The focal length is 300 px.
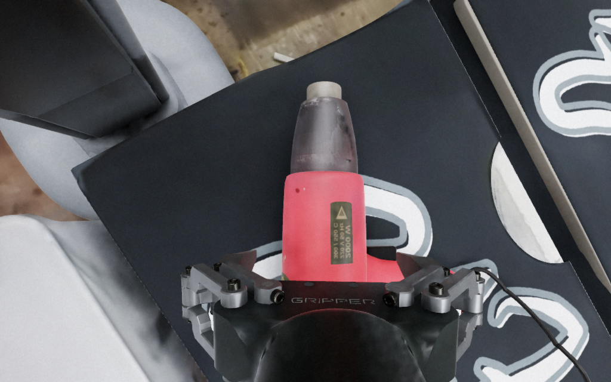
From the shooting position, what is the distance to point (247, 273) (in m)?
0.13

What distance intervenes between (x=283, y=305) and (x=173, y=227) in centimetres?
19.8

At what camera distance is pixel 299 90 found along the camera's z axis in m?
0.31

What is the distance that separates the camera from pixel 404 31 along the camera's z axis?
344mm

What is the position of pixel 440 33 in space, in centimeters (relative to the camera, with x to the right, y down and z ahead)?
(15.7, -18.4, 35.5)

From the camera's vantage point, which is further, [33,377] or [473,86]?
[473,86]

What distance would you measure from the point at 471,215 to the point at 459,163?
61mm

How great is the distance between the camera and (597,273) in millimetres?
404

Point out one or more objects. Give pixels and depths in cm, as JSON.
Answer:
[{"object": "heat gun cable", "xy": [535, 316], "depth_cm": 32.5}]

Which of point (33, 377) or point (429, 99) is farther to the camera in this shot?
point (429, 99)

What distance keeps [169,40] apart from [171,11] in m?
0.09

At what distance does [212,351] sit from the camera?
0.427 feet

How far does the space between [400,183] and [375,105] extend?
0.293 ft

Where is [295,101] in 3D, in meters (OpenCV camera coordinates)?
(-0.010, -0.092, 0.312)

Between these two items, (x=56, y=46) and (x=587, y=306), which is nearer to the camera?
(x=56, y=46)

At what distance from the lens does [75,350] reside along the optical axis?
25.7 centimetres

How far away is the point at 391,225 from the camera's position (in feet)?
1.08

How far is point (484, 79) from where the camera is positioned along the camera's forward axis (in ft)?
1.31
